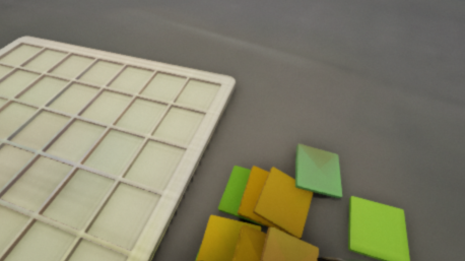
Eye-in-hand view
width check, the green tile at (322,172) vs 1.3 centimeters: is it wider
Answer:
yep
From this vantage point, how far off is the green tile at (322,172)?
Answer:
13.0 centimeters
